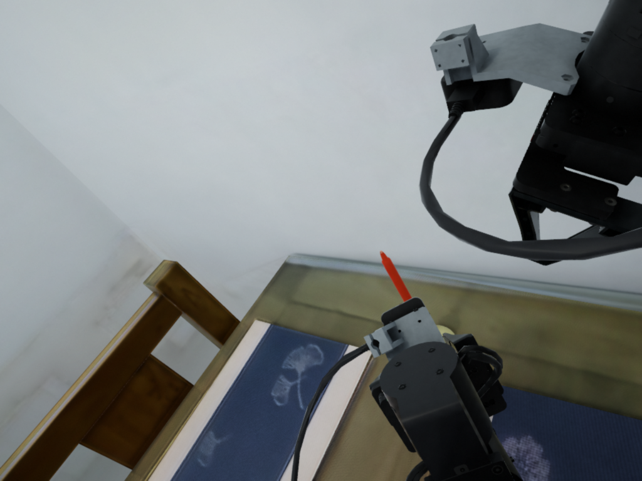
### Work out how far the surface at x=281, y=470 is from the red candle at x=402, y=287. In centimeters, please.
Around 32.1 centimetres

### What's the distance from my viewpoint to the surface at x=521, y=253, in centimeters?
Around 12.3 centimetres

### Would you say the red candle at x=402, y=287 or the surface at x=512, y=81 is farther from the camera?
The red candle at x=402, y=287

### Not the pixel distance, the real one: how far is the surface at x=633, y=155 from the surface at x=419, y=278, in centimeters?
Around 53.5 centimetres

